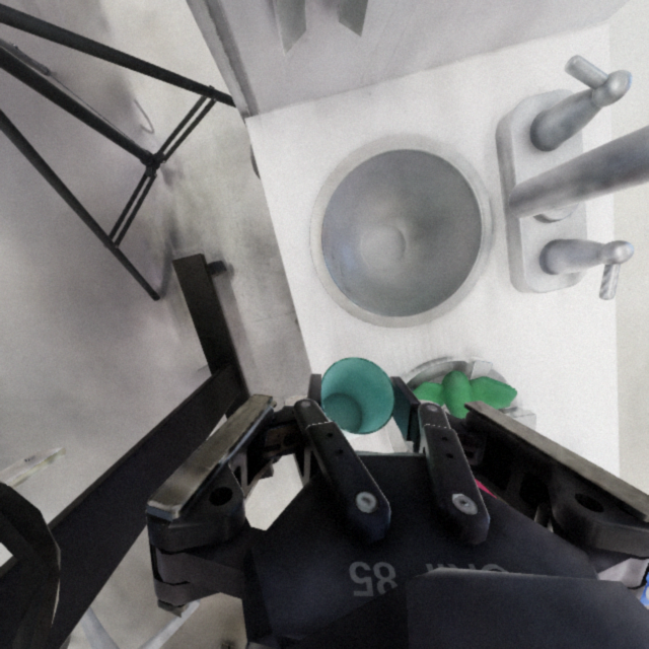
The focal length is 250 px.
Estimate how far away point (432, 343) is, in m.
0.243
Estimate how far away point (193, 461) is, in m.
0.074
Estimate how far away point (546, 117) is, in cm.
18.5
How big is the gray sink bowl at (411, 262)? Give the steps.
True span ≈ 16.4 cm
Edges: (401, 135), (401, 327)
Span in pixels = 327 − 135 = 192 px
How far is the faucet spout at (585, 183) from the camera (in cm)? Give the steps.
True span ≈ 1.9 cm
Edges: (575, 157), (592, 199)
Span in pixels = √((592 − 575)² + (199 − 157)²) = 45 px
Distance from the camera = focal length × true span ÷ span in pixels = 250 × 1.9 ÷ 45 = 10.6 cm
